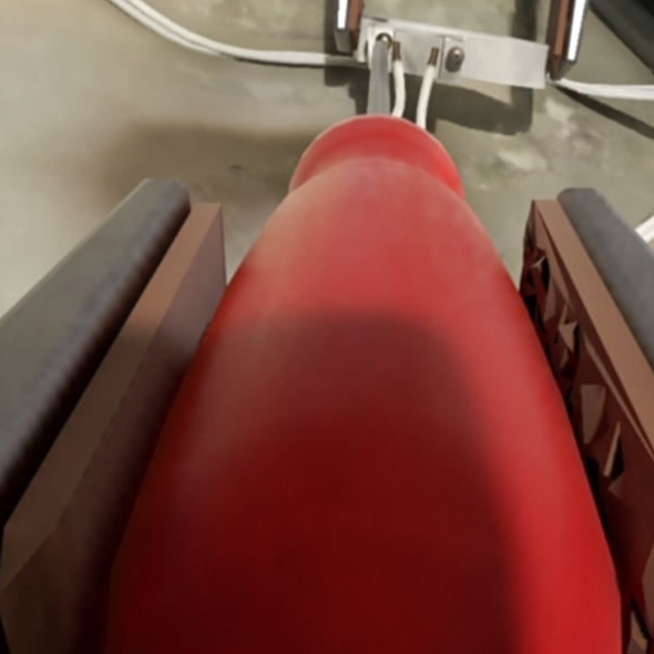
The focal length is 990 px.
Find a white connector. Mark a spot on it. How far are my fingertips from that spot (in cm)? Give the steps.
Where the fingertips would meet: pixel (372, 337), depth ≈ 8.7 cm
White connector: pixel (521, 63), depth ≈ 29.6 cm
Ahead = object depth - fingertip depth = 29.6 - 8.7 = 20.9 cm
Right of the fingertips ≈ 3.4 cm
Down from the fingertips ≈ -10.0 cm
Total distance = sqrt(ahead^2 + right^2 + down^2) = sqrt(20.9^2 + 3.4^2 + (-10.0)^2) = 23.4 cm
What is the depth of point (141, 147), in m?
0.289
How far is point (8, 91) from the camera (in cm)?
28.1
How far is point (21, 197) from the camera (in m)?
0.268
